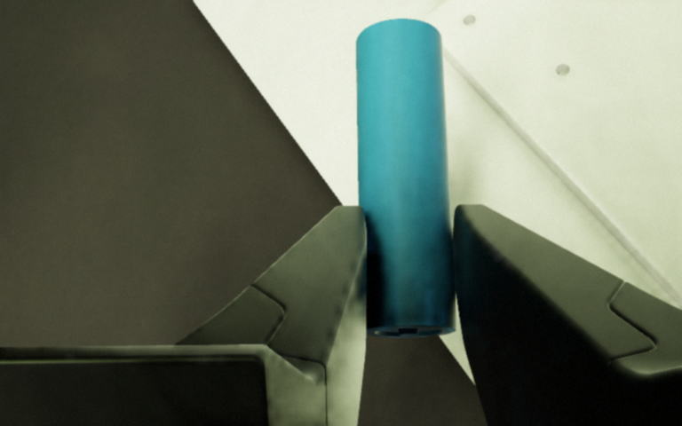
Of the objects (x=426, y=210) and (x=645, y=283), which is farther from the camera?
(x=645, y=283)

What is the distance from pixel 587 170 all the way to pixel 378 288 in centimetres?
9.1

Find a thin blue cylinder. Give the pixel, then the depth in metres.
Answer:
[397, 229], 0.107 metres

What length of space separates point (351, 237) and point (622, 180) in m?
0.104

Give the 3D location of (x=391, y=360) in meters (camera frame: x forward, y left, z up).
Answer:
(0.190, -0.013, -0.038)

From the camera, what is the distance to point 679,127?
17.4 centimetres

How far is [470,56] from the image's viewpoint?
7.76 inches

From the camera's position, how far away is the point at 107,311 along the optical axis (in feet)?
0.727

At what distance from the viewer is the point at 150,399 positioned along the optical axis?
3.8cm

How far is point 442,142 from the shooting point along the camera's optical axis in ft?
0.374

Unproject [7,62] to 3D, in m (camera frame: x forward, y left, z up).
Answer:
(0.273, 0.124, 0.056)

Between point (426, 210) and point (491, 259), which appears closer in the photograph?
point (491, 259)

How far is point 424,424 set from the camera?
182 mm

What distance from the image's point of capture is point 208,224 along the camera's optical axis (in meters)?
0.222

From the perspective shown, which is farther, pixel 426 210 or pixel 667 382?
pixel 426 210

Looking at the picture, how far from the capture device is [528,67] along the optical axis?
191 mm

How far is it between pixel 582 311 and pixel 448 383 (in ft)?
0.390

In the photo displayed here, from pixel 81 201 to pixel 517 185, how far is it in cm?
14.0
